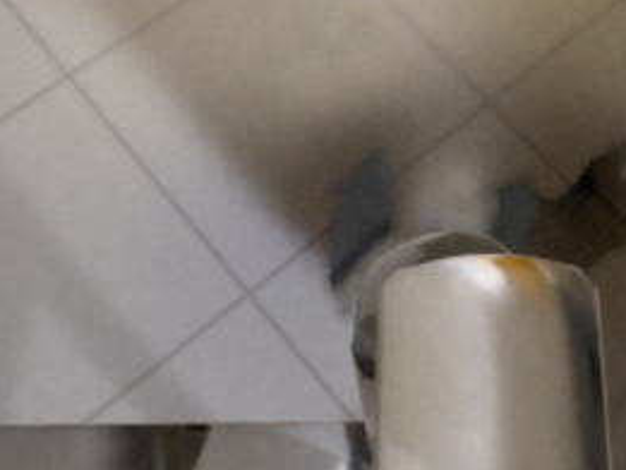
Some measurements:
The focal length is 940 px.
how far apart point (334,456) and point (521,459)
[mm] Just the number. 216
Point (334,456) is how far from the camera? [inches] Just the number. 15.2
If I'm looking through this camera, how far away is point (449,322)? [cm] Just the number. 18.8
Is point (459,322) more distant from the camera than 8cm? Yes.
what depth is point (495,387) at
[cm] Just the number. 18.2
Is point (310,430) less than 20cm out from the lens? No.
